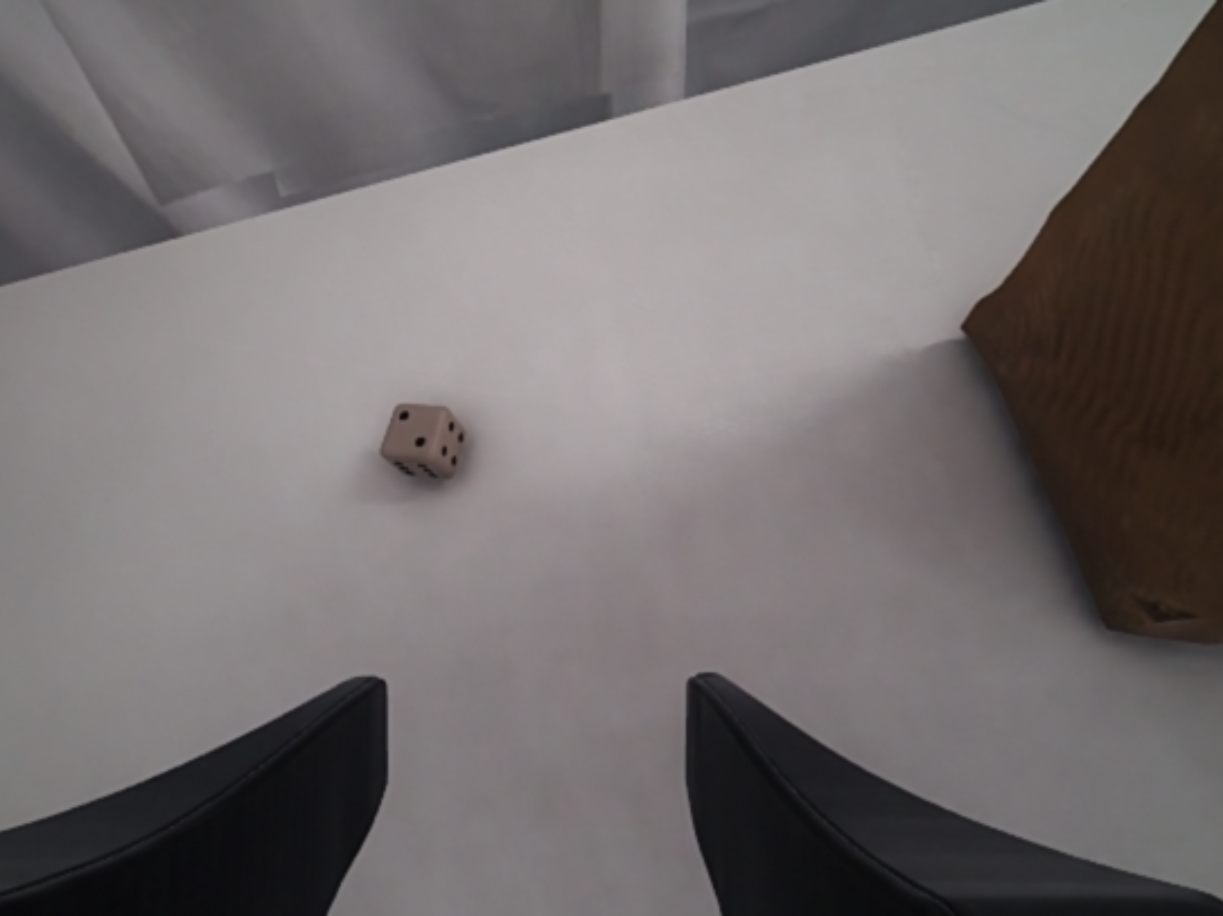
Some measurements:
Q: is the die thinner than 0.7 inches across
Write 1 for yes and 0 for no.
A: 0
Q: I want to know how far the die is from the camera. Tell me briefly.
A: Along the camera's viewing axis, the die is 9.8 inches out.
